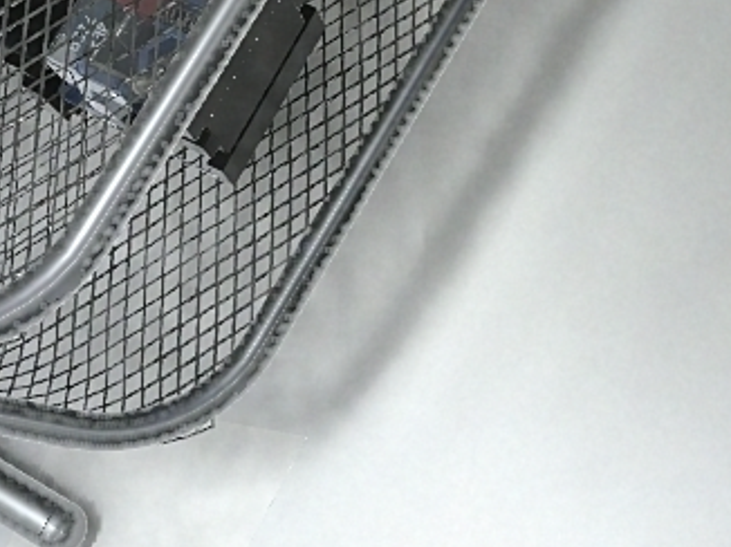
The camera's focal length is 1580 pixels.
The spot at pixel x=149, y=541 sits 29 centimetres from the camera.
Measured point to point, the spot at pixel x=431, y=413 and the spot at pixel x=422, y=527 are 2 centimetres apart.
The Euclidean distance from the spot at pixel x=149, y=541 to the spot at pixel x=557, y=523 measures 7 centimetres.
